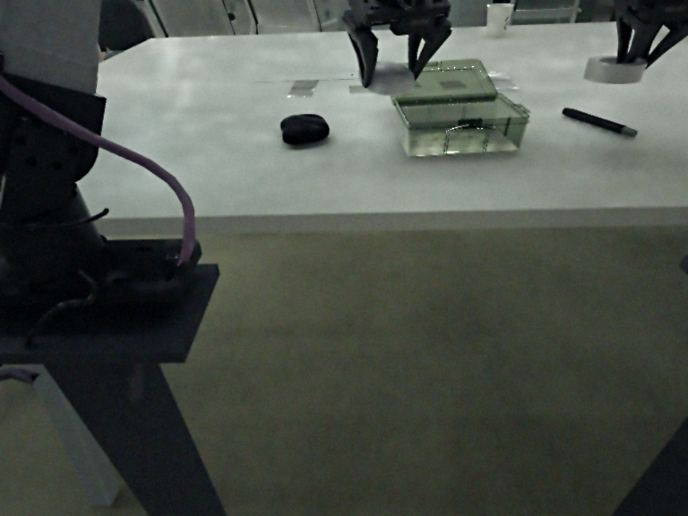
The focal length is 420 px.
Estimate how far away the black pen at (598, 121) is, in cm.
68.0
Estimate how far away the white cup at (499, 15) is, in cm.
127.2
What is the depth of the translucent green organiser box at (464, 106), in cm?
60.5
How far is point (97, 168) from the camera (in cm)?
59.4
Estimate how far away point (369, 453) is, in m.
1.024
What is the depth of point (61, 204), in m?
0.278
